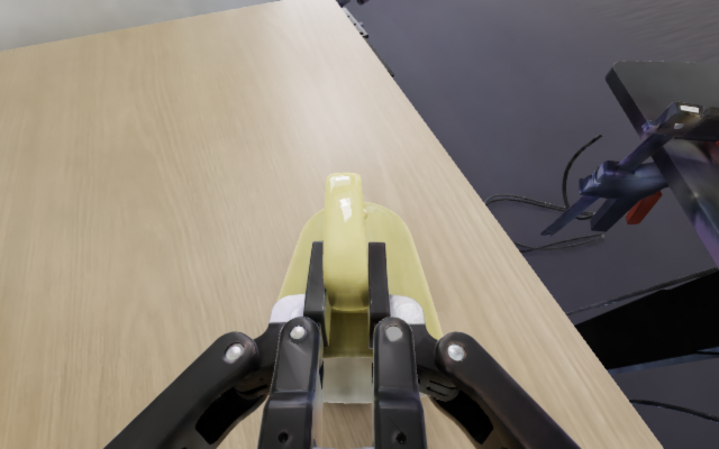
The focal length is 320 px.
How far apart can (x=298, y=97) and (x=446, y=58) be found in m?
1.606

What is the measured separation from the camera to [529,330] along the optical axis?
246 millimetres

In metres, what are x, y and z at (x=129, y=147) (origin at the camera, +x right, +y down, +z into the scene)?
(-0.240, -0.080, 0.337)

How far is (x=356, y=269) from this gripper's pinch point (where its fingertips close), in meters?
0.030

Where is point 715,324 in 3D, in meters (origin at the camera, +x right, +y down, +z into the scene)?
(0.390, 0.110, 0.354)

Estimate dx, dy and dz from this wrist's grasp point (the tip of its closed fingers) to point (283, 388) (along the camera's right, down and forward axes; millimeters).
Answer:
(-16, 30, -55)

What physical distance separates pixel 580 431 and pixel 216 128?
41.1 centimetres

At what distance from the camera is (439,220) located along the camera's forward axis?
0.970ft

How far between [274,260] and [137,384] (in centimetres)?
12.5

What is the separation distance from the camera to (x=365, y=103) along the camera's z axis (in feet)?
1.236

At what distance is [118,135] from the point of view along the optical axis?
0.345m

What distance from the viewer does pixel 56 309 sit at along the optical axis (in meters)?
0.250

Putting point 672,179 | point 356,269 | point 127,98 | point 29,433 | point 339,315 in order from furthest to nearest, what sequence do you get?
1. point 127,98
2. point 672,179
3. point 29,433
4. point 339,315
5. point 356,269

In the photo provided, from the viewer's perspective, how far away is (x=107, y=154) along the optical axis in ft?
1.087

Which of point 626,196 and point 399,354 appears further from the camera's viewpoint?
point 626,196

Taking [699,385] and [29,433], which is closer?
[29,433]

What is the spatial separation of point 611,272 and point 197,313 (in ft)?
4.262

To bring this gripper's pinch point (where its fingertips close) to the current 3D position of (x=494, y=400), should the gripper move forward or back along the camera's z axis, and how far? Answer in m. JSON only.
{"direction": "back", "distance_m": 0.057}

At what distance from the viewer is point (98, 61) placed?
0.412 meters

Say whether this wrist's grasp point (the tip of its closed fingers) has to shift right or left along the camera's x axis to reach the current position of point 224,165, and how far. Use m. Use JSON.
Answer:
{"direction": "left", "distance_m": 0.132}

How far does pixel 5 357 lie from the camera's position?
0.759ft

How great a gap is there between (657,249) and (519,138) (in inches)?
25.41

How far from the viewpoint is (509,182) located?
4.227 feet

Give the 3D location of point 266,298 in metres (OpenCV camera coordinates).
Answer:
(-0.074, 0.058, 0.256)

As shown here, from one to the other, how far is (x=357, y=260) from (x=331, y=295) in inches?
0.66

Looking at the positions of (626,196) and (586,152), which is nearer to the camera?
(626,196)

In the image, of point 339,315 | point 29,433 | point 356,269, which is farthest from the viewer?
point 29,433
